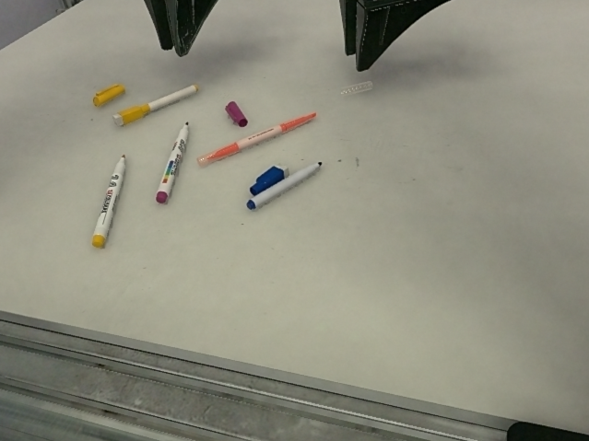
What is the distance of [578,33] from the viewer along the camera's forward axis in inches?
26.69

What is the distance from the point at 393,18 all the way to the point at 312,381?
37.2 cm

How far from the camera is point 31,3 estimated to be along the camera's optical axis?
0.995m

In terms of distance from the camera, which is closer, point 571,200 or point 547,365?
point 547,365

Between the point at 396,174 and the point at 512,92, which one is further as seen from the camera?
the point at 512,92

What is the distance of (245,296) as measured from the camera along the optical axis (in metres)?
0.393

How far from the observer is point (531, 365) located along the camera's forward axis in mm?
329

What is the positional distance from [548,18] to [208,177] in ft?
1.682

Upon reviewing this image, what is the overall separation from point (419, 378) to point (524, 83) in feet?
1.306

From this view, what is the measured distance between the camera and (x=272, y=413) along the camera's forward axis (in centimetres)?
32.7

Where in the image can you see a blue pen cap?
(276, 173)

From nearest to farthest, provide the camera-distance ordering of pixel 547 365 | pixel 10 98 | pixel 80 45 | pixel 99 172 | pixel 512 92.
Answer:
pixel 547 365, pixel 99 172, pixel 512 92, pixel 10 98, pixel 80 45

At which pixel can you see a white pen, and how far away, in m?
(302,175), 0.491 m

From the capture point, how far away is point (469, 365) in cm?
33.3

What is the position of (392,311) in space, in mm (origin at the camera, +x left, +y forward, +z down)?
(-65, 370, 61)

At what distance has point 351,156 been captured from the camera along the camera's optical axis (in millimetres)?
518

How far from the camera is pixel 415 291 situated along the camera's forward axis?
1.254 feet

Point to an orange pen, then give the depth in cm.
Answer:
(201,159), 52.4 cm

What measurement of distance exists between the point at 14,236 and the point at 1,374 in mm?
147

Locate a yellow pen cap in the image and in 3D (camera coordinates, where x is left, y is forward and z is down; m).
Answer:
(110, 94), at (0.222, 0.657, -0.152)

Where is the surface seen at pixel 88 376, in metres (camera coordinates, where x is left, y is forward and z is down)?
(0.135, 0.360, 0.102)
